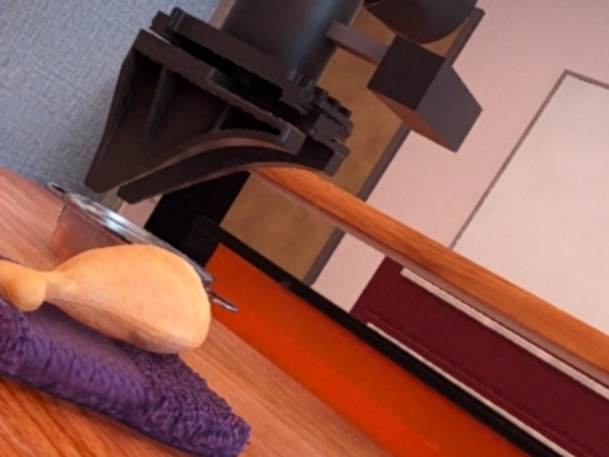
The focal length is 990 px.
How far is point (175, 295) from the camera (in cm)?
34.3
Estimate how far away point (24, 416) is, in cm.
27.7
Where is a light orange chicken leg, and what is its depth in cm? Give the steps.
Pixel: (158, 305)
Endpoints: (90, 326), (114, 246)
Size in pixels = √((114 - 90)² + (326 - 246)²) = 84 px
Actual size ≈ 2.9 cm
Distance from the camera = focal length × actual size / size in pixels = 990 × 2.9 / 84 = 34.2 cm
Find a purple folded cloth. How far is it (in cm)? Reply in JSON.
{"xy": [148, 405], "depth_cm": 31.7}
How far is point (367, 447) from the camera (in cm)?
54.3
